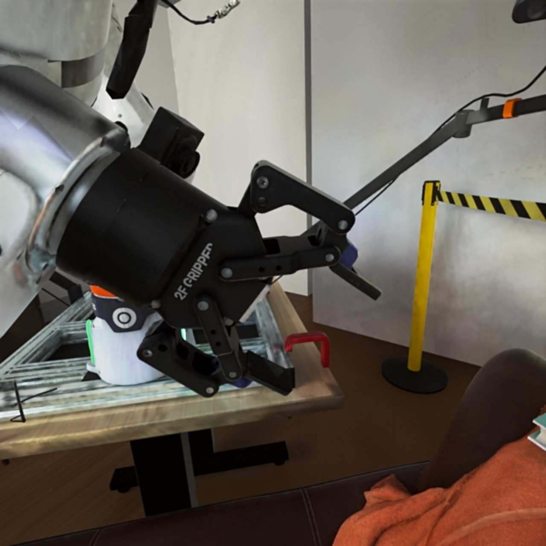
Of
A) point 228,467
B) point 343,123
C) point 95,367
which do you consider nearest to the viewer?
point 95,367

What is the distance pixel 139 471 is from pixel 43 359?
0.985ft

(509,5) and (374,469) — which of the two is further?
(509,5)

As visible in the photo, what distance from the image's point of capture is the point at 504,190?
1541 millimetres

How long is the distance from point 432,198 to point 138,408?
1451 millimetres

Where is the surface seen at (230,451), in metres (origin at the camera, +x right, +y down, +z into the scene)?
(-0.167, 0.695, 1.230)

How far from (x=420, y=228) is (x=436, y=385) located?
81.3cm

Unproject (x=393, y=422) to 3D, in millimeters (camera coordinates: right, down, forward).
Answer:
(547, 676, 1434)

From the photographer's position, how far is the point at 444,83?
5.174 feet

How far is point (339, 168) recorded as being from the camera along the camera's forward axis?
2.016m

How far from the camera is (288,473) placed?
1208mm

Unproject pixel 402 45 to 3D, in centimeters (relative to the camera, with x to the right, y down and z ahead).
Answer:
(67.3, -118.5, 164.3)

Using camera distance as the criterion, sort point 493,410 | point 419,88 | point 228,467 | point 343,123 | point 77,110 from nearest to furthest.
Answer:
1. point 77,110
2. point 493,410
3. point 228,467
4. point 419,88
5. point 343,123

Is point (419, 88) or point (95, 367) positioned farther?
point (419, 88)

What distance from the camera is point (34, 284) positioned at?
16.7cm

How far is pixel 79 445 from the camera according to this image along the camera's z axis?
463mm

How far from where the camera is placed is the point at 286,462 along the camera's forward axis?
125.5 cm

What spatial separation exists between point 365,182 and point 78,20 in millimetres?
1939

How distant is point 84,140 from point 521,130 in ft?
6.200

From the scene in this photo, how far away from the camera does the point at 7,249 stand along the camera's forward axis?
122 millimetres

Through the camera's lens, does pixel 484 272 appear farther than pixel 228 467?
Yes

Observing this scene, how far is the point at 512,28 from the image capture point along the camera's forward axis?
1.383 meters

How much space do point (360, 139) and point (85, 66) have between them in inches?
76.11
